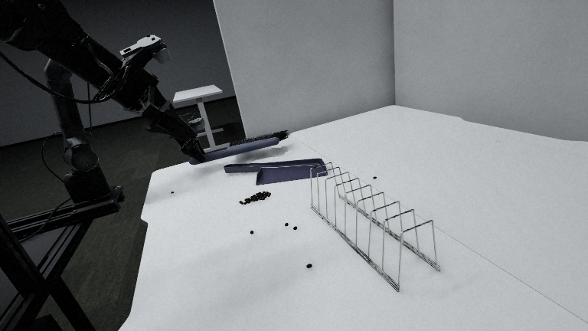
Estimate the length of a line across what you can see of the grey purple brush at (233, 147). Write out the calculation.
Real span ≈ 33.0 cm
Edge pixels: (203, 155), (287, 134)
Span in the image = √((287 - 203)² + (155 - 134)²) = 87 px
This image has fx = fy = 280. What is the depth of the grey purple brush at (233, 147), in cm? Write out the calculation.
Depth = focal length × real span / span in the image = 280 × 33.0 / 87 = 106.2 cm
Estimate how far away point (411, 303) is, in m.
0.41
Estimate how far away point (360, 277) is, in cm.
46.8
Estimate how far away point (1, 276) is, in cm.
62.2
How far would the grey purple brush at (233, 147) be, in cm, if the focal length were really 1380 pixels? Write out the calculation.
Depth = focal length × real span / span in the image = 1380 × 33.0 / 87 = 523.4 cm
